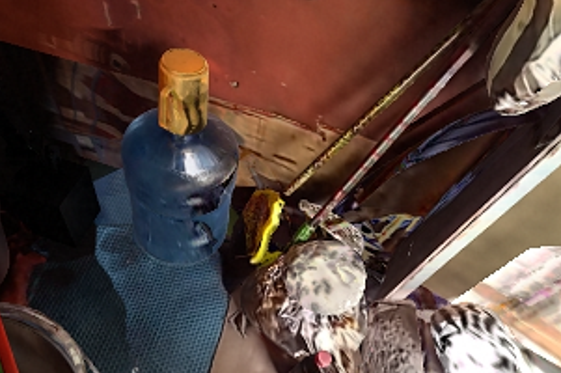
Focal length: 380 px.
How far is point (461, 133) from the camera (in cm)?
70.1
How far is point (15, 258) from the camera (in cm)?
100.0
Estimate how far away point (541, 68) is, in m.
0.444
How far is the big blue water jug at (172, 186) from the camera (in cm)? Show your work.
Physical size ≈ 23.7 cm
Endpoints: (126, 186), (234, 186)
Size in pixels = 234 - 126 = 108 px
Distance = focal length * physical size / size in pixels = 380 * 23.7 / 108 = 83.4 cm
